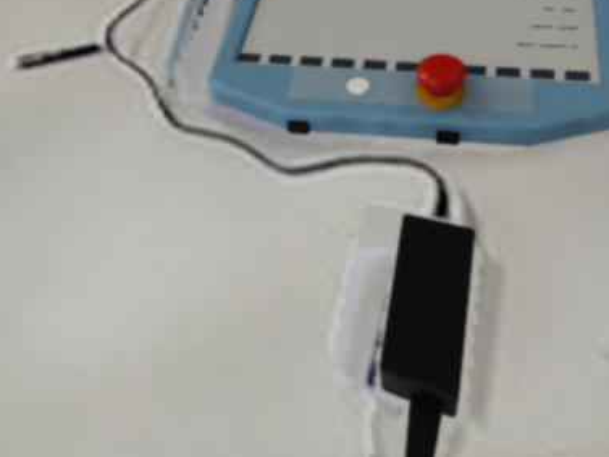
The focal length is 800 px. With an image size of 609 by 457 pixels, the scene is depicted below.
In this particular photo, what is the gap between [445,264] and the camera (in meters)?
0.504

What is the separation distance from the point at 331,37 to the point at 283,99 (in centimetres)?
7.8

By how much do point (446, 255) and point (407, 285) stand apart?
0.105 ft

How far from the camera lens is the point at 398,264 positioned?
507 millimetres

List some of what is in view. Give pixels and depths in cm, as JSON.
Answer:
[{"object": "black power bricks", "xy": [435, 280], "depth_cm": 49.8}, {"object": "teach pendant", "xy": [298, 34], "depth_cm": 61.7}]

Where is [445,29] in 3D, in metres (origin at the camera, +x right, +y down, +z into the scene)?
(0.108, -0.153, 0.605)

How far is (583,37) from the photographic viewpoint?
58.6cm

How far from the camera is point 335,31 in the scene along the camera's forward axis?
615mm

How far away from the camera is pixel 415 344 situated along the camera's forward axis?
477mm

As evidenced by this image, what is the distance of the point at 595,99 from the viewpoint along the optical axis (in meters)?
0.542

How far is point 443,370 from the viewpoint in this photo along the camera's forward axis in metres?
0.467

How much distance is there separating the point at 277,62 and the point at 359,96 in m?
0.076

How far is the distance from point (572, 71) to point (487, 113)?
0.256 ft

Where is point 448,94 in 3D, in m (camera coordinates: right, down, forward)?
(0.099, -0.092, 0.545)

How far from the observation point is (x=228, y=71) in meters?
0.591
